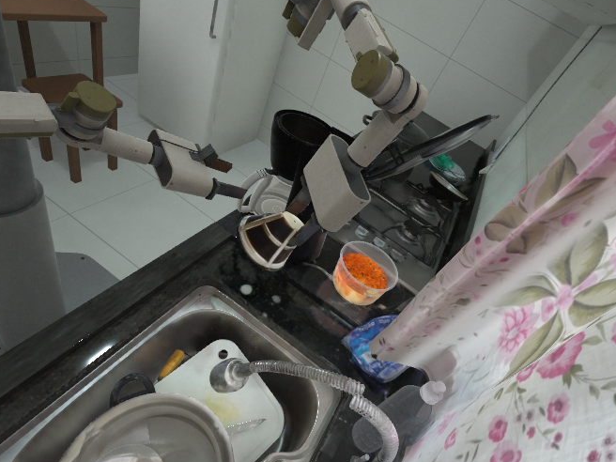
camera to the filter holder at <273, 238> distance pls
Answer: ~62.3 centimeters
How far does the point at <115, 241> lie from the point of view of this shot?
Answer: ~184.1 centimeters
Estimate the distance between the camera and the point at <397, 181>.
Answer: ~126.9 centimeters
Could you estimate how far the point at <91, 456> is from the camera?
Answer: ~58.3 centimeters
distance from camera to the point at <203, 173>?
Answer: ~67.2 centimeters
Estimate how far from the lens the point at <127, 180> is.
Answer: ~218.6 centimeters
Pick the farther one: the point at <208, 82> or the point at <68, 400>.
Answer: the point at <208, 82>
Estimate, in the real 3D scene, the distance from the filter holder at <273, 238> to the point at <68, 400>.
Answer: ~42.5 centimeters
